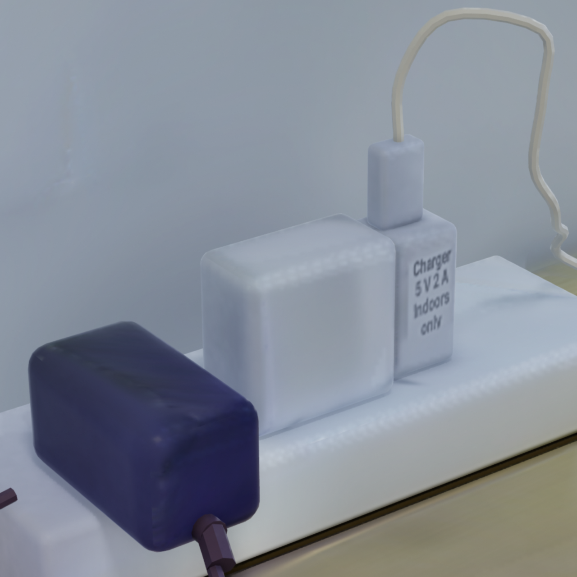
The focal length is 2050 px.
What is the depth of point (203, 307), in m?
0.534
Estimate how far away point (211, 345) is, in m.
0.536
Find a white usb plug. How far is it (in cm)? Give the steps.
Location: (396, 206)
Endpoints: (395, 142), (395, 227)
Span in pixels = 227 - 142 = 85 px
True span: about 2.4 cm
Depth = focal length * true span / span in pixels = 2050 * 2.4 / 85 = 57.9 cm
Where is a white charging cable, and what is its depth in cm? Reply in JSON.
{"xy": [526, 22], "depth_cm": 52.9}
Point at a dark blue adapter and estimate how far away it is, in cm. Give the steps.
Location: (193, 484)
Endpoints: (29, 357), (254, 514)
Span in pixels = sqrt((254 - 29)^2 + (514 - 357)^2) = 274 px
True span: about 6.9 cm
Depth = focal length * true span / span in pixels = 2050 * 6.9 / 274 = 51.6 cm
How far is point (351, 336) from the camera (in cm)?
53.8
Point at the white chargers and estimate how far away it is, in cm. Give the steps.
Location: (312, 341)
Endpoints: (202, 352), (394, 297)
Span in pixels = sqrt((394 - 202)^2 + (352 - 297)^2) = 200 px
True span: about 5.3 cm
Depth = focal length * true span / span in pixels = 2050 * 5.3 / 200 = 54.3 cm
